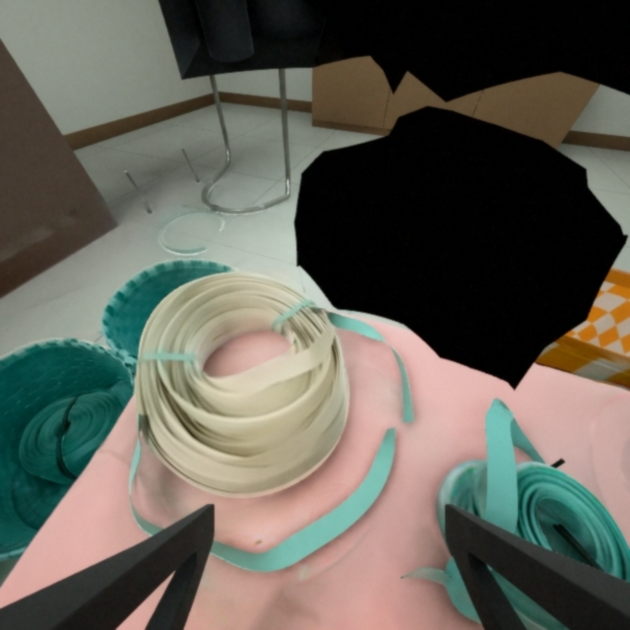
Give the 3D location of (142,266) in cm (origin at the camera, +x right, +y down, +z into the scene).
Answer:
(-59.5, -16.8, 83.9)

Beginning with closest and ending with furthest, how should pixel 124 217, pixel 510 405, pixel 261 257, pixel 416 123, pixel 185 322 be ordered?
1. pixel 416 123
2. pixel 185 322
3. pixel 510 405
4. pixel 261 257
5. pixel 124 217

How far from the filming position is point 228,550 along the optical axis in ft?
0.578

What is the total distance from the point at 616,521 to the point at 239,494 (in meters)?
0.302

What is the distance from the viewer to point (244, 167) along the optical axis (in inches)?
55.26

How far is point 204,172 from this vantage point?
1.348 meters

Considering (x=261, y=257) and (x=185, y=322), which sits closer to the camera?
(x=185, y=322)

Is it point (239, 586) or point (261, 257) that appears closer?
point (239, 586)

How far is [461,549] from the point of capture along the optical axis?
8.7 centimetres

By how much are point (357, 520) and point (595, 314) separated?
0.668 meters

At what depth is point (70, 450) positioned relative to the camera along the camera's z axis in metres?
0.438

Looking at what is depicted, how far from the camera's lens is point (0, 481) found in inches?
16.75

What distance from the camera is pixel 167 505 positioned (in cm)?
19.9

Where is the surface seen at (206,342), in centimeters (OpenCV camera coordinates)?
(-11.9, 3.0, 26.7)

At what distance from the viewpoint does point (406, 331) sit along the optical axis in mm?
316

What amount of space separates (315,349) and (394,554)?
0.537ft

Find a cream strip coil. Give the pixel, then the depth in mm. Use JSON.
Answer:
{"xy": [283, 444], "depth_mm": 162}

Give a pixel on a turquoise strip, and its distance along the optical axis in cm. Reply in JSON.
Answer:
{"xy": [502, 485], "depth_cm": 15.3}

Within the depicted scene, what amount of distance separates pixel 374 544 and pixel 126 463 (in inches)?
8.65
